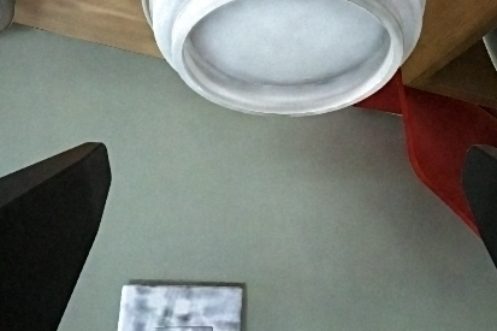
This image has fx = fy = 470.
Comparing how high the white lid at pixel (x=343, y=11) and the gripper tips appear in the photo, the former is higher.
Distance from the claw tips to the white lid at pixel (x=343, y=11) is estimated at 68 millimetres.
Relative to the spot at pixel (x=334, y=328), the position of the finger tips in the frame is higher.
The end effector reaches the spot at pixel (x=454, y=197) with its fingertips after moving 85 millimetres to the right, 67 millimetres down and 88 millimetres forward.
